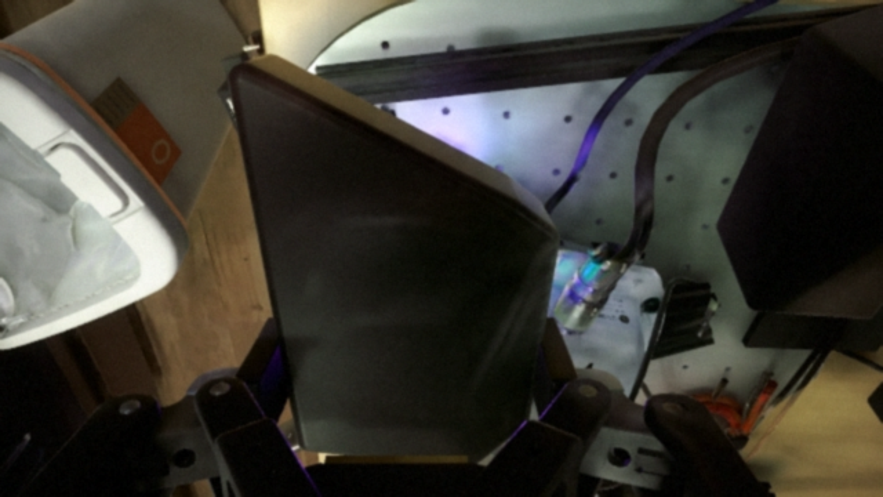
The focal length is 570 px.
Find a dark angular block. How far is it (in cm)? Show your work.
Location: (359, 196)
Opposite edges: (266, 279), (553, 224)
Size in pixels = √((553 − 266)² + (279 − 224)²) = 292 px
Actual size ≈ 7.8 cm
Distance = focal length × actual size / size in pixels = 570 × 7.8 / 292 = 15.2 cm
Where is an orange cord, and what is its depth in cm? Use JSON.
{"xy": [736, 416], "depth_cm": 55.0}
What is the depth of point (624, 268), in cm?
30.3
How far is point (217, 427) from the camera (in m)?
0.12
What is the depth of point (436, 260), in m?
0.15
